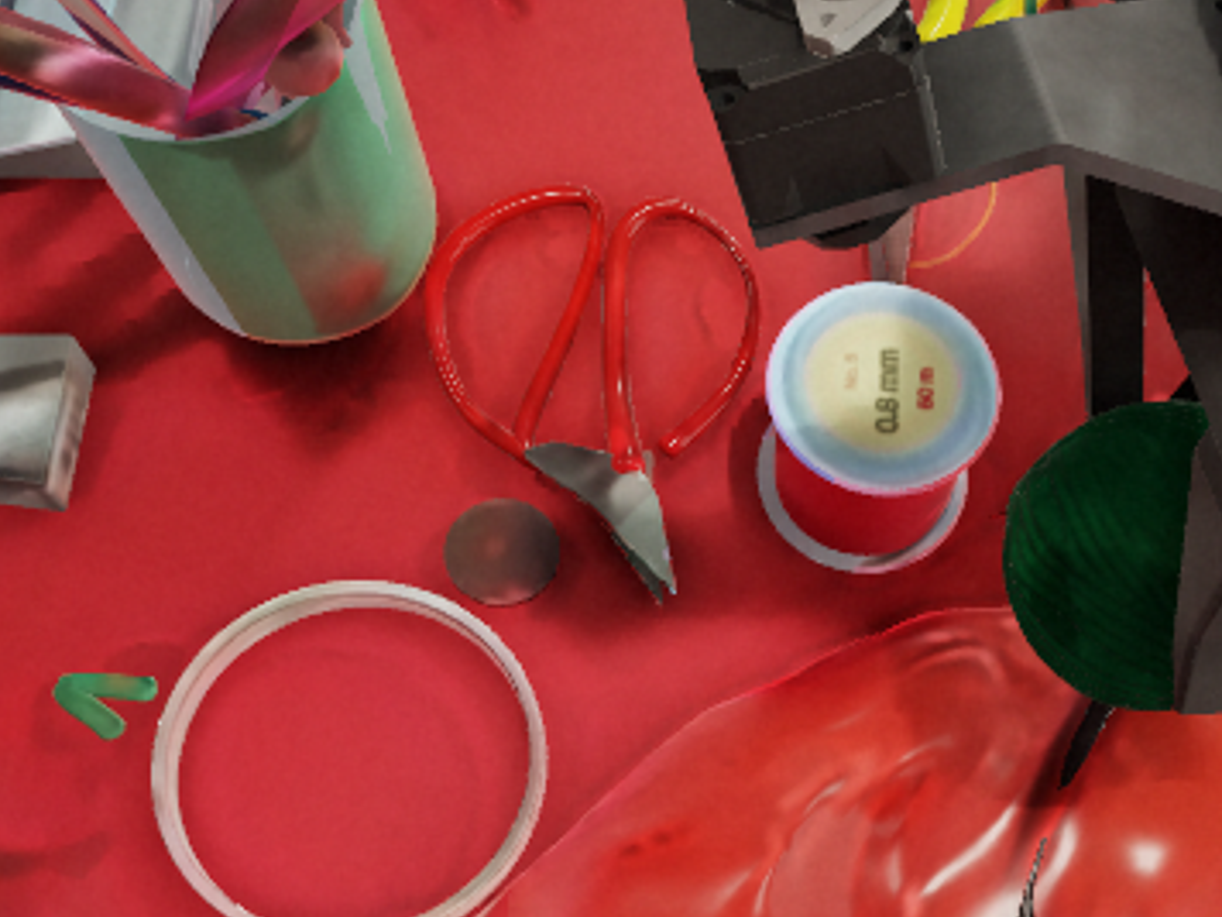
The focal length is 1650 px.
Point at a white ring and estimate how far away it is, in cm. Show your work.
Pixel: (334, 592)
Edge pixels: (151, 767), (545, 767)
Size in the image = 545 - 151 = 394 px
Real size ≈ 8.4 cm
Depth = focal length × real size / size in the image = 1650 × 8.4 / 394 = 35.2 cm
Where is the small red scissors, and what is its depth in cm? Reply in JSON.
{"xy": [602, 485], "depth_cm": 38.7}
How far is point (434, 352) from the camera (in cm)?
39.6
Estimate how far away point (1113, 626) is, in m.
0.28
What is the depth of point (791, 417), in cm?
35.4
